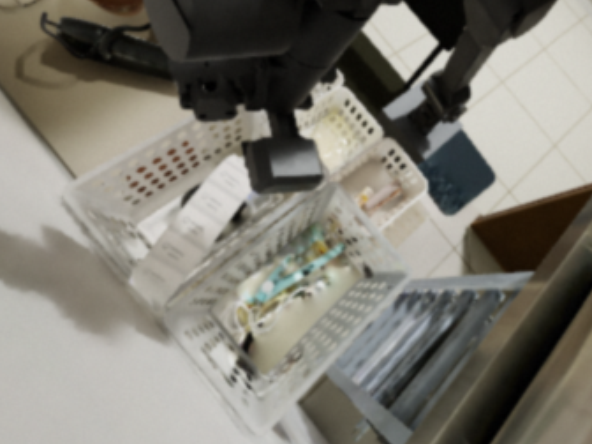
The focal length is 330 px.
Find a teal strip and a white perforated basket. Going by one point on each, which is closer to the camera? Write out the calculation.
Teal strip: at (266, 286), depth ≈ 48.9 cm
White perforated basket: at (258, 402), depth ≈ 43.6 cm
Compare the depths: 43.6 < 48.9
Closer to the camera: white perforated basket
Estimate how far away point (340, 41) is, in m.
0.21
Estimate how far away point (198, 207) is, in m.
0.40
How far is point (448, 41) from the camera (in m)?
0.88
